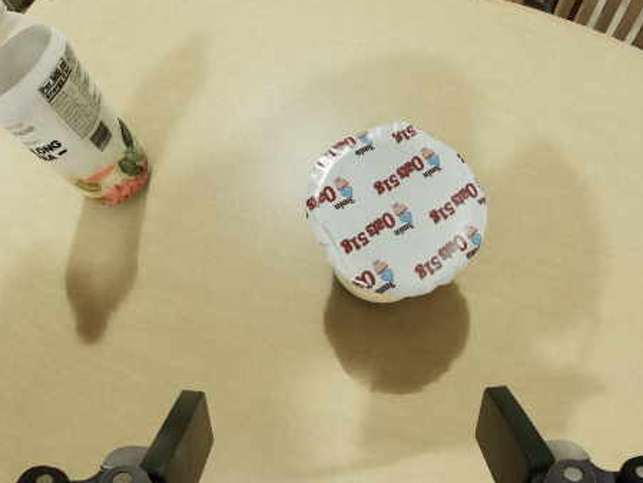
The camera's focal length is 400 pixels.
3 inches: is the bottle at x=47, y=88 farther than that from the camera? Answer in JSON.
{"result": true}
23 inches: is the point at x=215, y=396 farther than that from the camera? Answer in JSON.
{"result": false}
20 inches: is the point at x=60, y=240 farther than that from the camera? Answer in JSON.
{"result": false}
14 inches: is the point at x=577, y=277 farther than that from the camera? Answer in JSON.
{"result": false}
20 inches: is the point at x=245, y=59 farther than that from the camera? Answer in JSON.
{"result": false}
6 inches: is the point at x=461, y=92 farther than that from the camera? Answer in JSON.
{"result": true}
